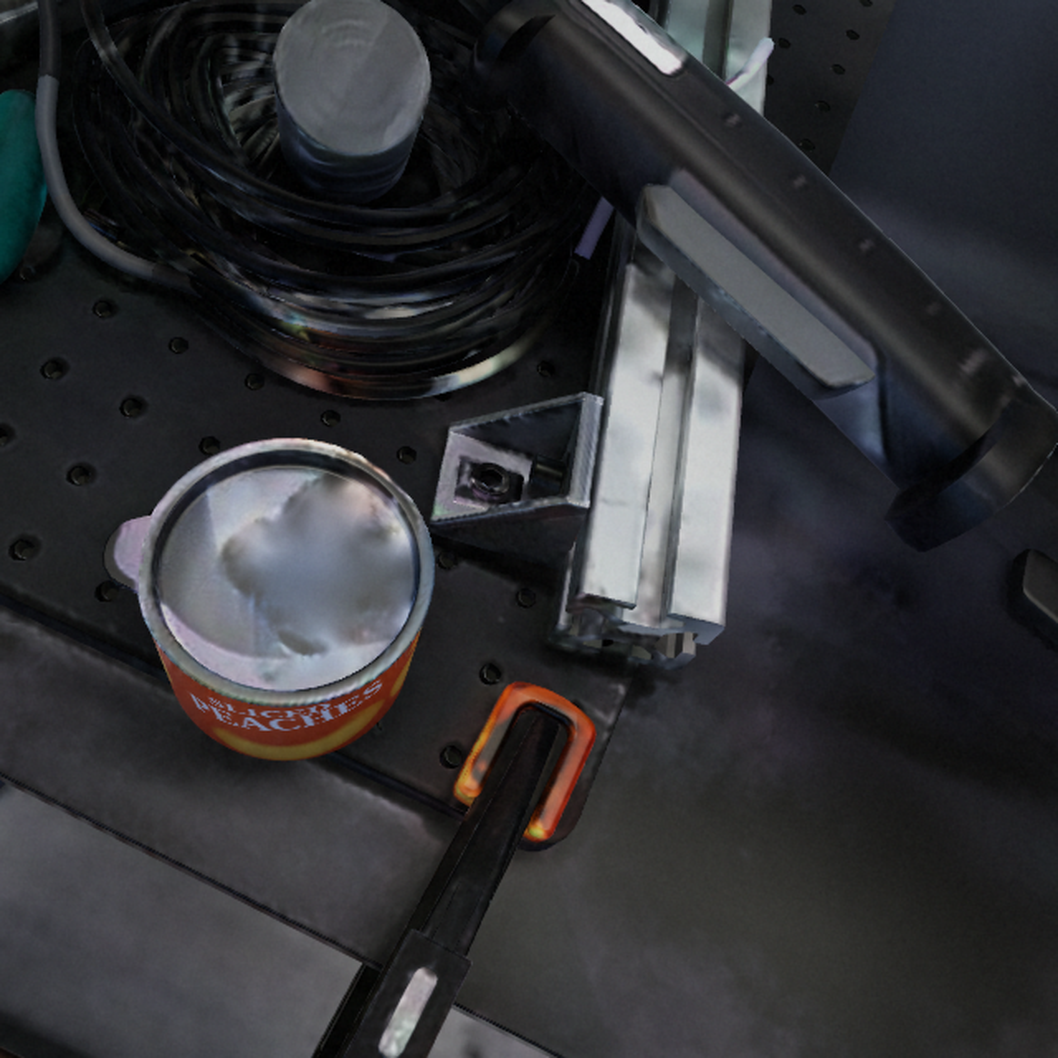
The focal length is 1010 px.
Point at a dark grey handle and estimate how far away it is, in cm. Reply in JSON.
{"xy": [556, 55], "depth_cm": 27.6}
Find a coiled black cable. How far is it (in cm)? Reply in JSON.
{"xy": [232, 73], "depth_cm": 33.2}
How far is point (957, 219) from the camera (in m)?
0.423
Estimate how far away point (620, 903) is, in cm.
27.7
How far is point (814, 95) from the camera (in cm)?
41.4
